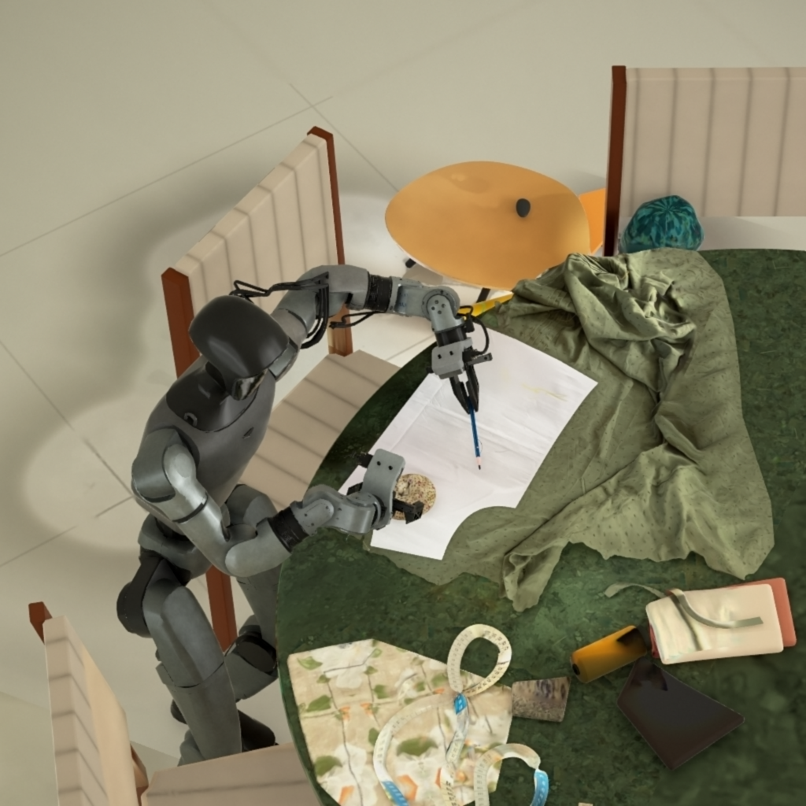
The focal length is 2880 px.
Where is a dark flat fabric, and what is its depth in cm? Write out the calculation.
Position in the image: (684, 726)
Opposite edges: (621, 691), (710, 745)
Size in the image = sqrt((710 - 621)**2 + (745 - 691)**2) = 104 px
Physical size ~ 15.7 cm
Distance from the camera = focal length * physical size / size in the image = 2880 * 15.7 / 104 = 434.8 cm
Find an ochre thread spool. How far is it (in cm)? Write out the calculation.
Position in the image: (639, 643)
Opposite edges: (573, 670), (649, 635)
Size in the image = sqrt((649 - 573)**2 + (670 - 635)**2) = 84 px
Physical size ~ 12.6 cm
Distance from the camera = focal length * physical size / size in the image = 2880 * 12.6 / 84 = 432.0 cm
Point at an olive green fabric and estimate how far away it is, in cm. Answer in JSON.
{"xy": [663, 331], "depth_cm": 474.4}
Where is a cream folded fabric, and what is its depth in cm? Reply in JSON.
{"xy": [752, 601], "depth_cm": 435.9}
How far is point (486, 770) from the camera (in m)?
4.207
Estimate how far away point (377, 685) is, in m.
4.312
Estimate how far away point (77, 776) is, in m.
4.000
